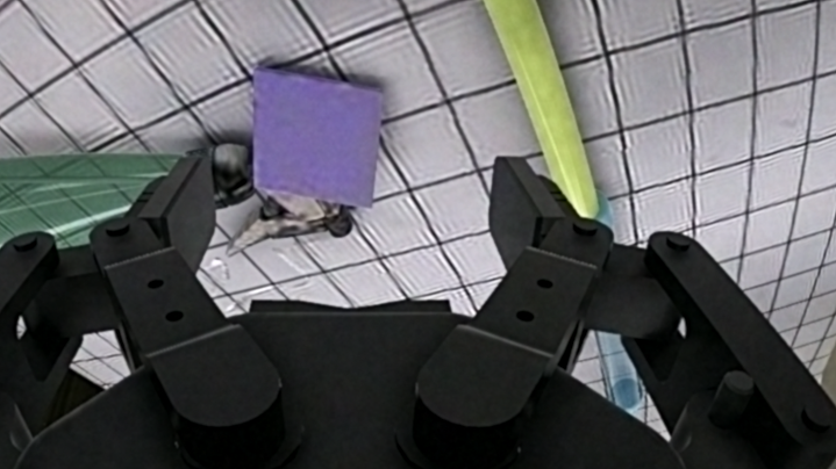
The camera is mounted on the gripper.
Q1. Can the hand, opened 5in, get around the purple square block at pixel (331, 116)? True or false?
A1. true

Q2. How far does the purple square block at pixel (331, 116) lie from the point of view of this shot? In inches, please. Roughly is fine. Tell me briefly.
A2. The distance from the camera to the purple square block at pixel (331, 116) is 10in.

